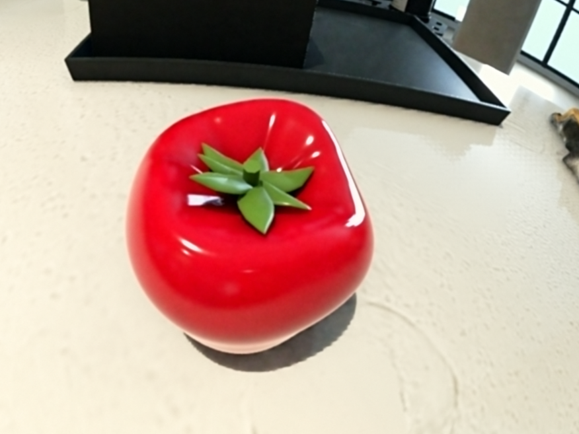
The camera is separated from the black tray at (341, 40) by 31.8 cm.
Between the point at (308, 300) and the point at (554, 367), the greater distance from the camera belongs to the point at (554, 367).
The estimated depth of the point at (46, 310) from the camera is 11.0 cm.
